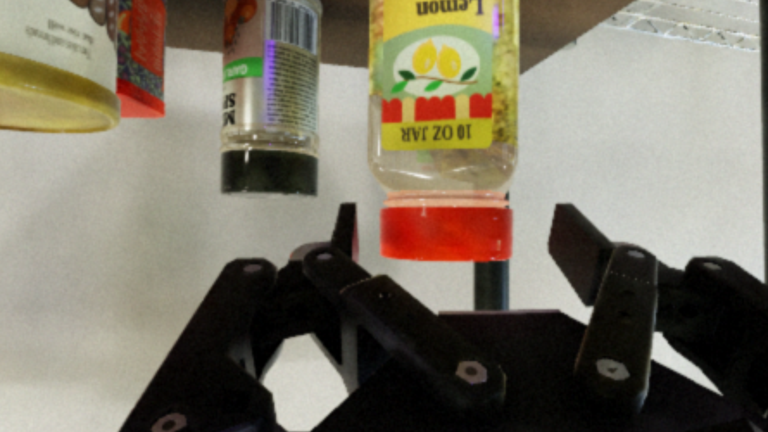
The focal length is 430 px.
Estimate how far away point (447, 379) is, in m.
0.072
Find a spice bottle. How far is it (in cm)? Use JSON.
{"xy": [271, 106], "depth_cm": 22.5}
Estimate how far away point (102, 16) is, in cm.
12.6
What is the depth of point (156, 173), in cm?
41.4
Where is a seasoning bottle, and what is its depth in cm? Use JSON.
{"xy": [459, 2], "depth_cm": 15.2}
